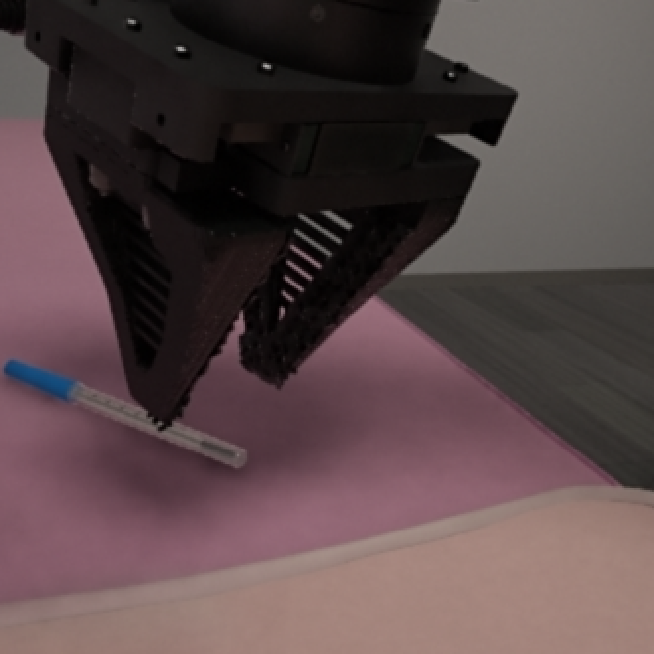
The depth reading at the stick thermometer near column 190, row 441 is 277 millimeters.
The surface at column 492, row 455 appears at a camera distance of 297 millimeters.
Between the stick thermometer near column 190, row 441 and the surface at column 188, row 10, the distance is 154 millimeters.
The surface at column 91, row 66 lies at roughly 157 millimeters from the camera.
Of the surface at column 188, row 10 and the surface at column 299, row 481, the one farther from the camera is the surface at column 299, row 481.
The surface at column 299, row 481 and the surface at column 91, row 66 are 155 millimeters apart.
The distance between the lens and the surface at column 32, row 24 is 166 millimeters.
